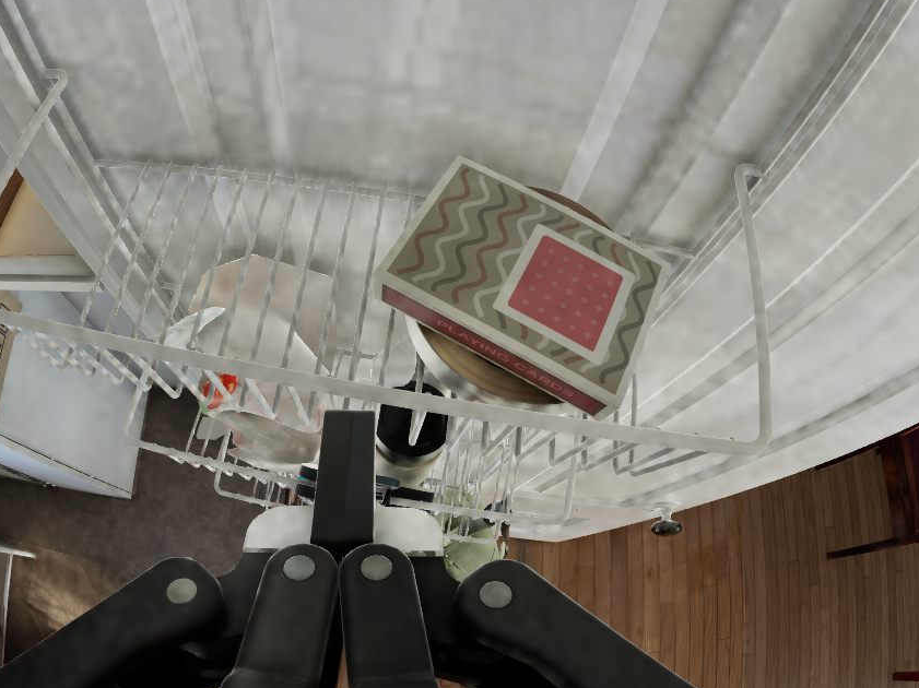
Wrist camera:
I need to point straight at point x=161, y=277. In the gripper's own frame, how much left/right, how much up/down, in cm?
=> Aligning the claw with point x=161, y=277 in the end effector's frame takes 14.8 centimetres left and 7.5 centimetres down.
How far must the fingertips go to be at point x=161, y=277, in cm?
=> The distance separating point x=161, y=277 from the fingertips is 28.9 centimetres.
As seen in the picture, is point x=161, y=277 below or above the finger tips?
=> Point x=161, y=277 appears above the finger tips in the picture.
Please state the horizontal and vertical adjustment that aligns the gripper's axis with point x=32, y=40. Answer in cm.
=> Aligning the claw with point x=32, y=40 in the gripper's own frame takes 14.4 centimetres left and 9.8 centimetres up.
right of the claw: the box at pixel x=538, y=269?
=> yep
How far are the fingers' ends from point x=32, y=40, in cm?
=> Straight-line range from the fingertips to point x=32, y=40: 21.6 centimetres.
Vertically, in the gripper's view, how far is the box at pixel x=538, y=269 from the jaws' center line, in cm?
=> In the wrist view, the vertical jog that puts the tool tip in line with the box at pixel x=538, y=269 is 0.8 centimetres up.
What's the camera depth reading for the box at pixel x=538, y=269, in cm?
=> The box at pixel x=538, y=269 sits 18.4 centimetres from the camera.
